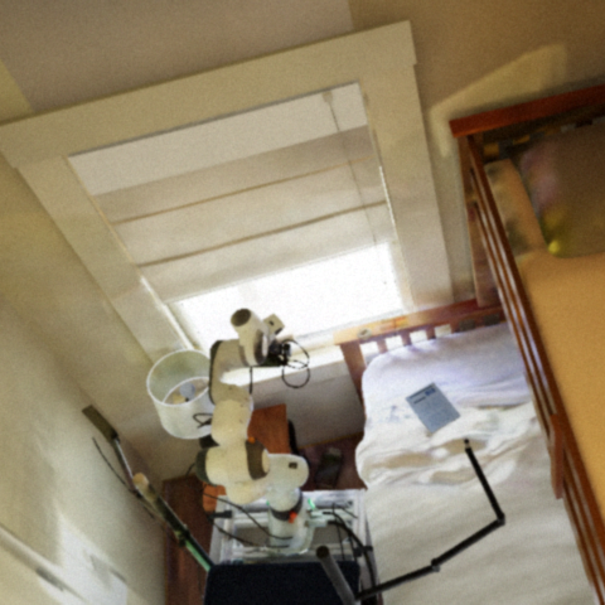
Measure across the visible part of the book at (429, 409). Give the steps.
Physical size ≈ 13.1 cm
Endpoints: (418, 418), (446, 397)
Size in the image = √((446 - 418)² + (418 - 397)²) = 35 px
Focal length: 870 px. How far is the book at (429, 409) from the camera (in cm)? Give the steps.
Distance from the camera = focal length · physical size / size in the image = 870 · 13.1 / 35 = 325.6 cm
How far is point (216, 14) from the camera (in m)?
2.283
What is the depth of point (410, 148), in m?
2.751
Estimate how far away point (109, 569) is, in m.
3.258
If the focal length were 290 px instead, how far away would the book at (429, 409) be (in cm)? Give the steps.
Distance from the camera = focal length · physical size / size in the image = 290 · 13.1 / 35 = 108.5 cm
